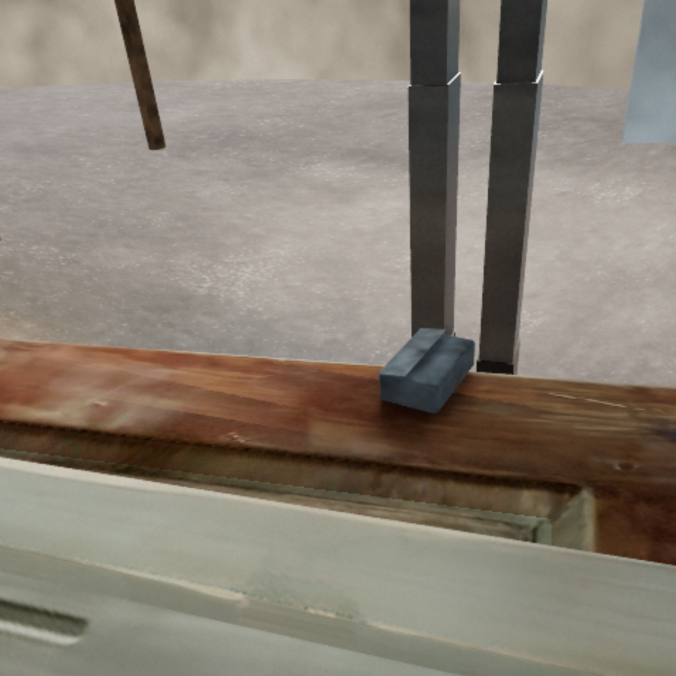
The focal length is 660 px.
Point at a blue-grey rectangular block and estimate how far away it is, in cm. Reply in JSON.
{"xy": [436, 374], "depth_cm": 52.2}
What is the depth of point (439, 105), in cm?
73.5
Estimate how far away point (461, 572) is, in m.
0.312
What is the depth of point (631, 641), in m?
0.274
